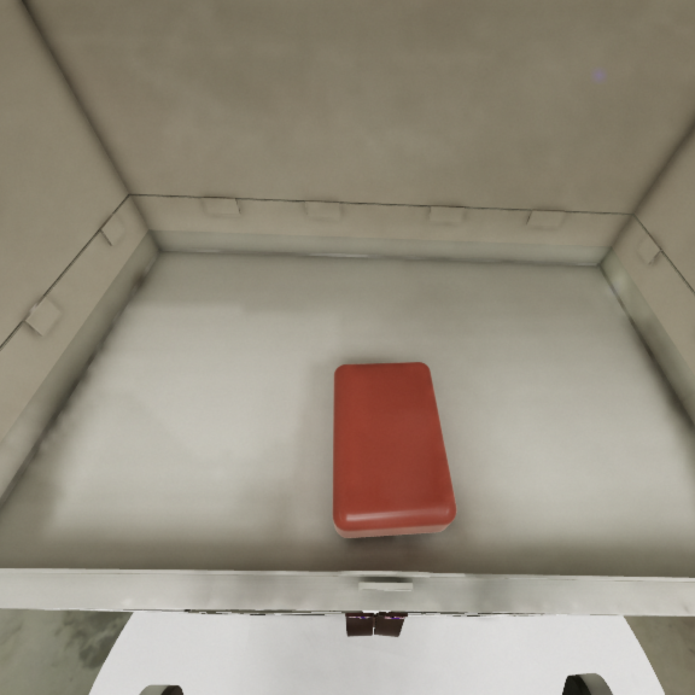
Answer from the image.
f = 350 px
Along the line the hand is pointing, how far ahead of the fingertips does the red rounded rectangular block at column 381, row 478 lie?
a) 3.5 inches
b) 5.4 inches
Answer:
a
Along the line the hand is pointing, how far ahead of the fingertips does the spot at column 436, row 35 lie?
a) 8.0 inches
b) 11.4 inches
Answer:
a
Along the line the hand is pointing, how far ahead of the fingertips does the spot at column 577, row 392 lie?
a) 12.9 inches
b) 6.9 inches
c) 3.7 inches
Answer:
b
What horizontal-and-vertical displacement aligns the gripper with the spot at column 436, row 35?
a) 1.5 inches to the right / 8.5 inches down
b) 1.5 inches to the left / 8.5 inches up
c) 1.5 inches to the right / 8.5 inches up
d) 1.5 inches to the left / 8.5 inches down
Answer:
c
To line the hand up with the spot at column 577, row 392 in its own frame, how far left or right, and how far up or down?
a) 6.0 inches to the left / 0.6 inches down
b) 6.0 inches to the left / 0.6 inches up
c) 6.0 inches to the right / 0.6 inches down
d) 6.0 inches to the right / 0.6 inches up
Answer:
c
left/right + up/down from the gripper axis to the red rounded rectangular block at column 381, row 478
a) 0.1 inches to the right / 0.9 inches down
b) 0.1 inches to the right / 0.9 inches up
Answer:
a
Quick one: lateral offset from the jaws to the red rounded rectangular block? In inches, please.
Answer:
0.1 inches to the right
